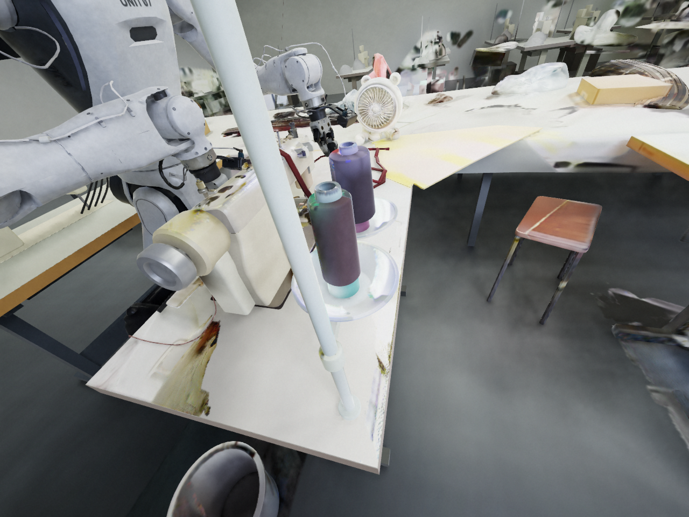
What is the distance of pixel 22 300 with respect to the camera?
729 millimetres

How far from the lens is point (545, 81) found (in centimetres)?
154.5

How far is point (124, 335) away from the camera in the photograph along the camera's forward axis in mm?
1219

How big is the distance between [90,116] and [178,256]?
10.61 inches

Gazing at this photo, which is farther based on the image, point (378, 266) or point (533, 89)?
point (533, 89)

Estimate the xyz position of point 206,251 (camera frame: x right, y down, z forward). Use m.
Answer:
(-0.220, -0.012, 0.401)

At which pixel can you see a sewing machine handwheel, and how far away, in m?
[160,270], 0.383 m

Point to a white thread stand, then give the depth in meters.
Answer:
(261,142), 0.120 meters

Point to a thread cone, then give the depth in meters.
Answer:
(329, 239), 0.242 meters

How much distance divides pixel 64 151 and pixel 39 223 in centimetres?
110.6

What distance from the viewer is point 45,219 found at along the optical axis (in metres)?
1.079

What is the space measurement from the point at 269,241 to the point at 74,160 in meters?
0.317

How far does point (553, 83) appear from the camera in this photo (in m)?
1.544

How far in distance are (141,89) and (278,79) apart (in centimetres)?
38.3

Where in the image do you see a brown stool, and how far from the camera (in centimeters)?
[546,221], 101.6 centimeters

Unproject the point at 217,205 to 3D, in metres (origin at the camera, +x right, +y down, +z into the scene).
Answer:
(-0.215, -0.089, 0.424)

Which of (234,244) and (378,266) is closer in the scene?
(378,266)

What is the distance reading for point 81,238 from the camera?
0.898m

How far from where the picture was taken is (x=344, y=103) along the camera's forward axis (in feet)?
5.928

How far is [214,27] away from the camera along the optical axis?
9.3 cm

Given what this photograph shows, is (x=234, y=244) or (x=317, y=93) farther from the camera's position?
(x=317, y=93)
